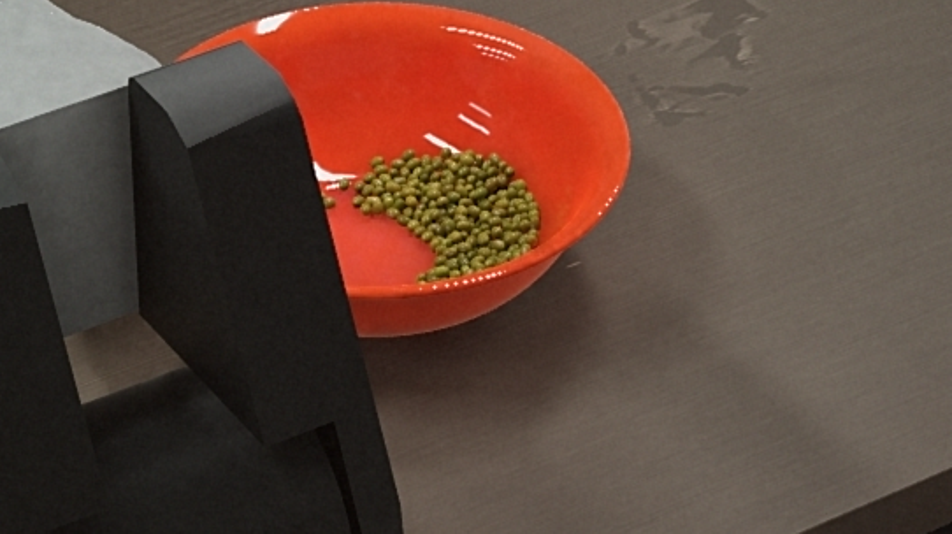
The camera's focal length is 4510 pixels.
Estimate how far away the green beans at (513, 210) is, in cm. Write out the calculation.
True size ≈ 2.3 cm
Opposite edges: (476, 224), (537, 202)
Size in pixels = √((537 − 476)² + (224 − 202)²) = 65 px
Distance = focal length × true size / size in pixels = 4510 × 2.3 / 65 = 159.6 cm
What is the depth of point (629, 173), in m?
1.634
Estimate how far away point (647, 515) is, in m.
1.476
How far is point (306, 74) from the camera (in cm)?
161.7
